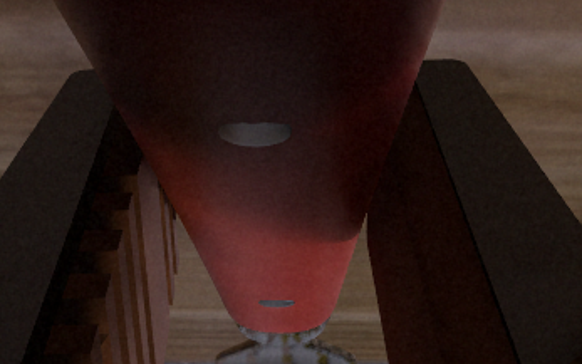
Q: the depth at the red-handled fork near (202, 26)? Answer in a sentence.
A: The red-handled fork near (202, 26) sits about 1.3 inches away.
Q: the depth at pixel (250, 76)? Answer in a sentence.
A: Pixel (250, 76) sits about 1.4 inches away.
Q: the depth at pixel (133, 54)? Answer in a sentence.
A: Pixel (133, 54) sits about 1.4 inches away.
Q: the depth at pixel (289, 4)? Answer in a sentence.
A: Pixel (289, 4) sits about 1.2 inches away.
